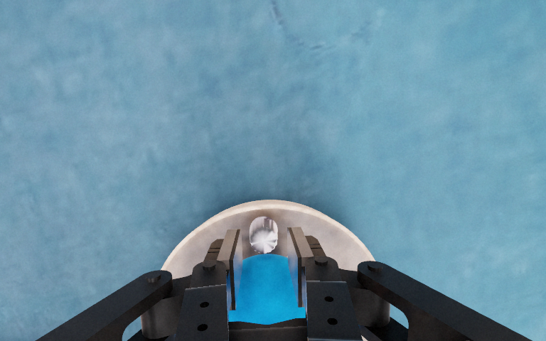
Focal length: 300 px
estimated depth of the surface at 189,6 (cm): 17.2
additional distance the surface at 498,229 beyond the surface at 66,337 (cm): 12.9
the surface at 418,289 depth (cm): 9.2
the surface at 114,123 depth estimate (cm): 18.2
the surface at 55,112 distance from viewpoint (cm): 17.9
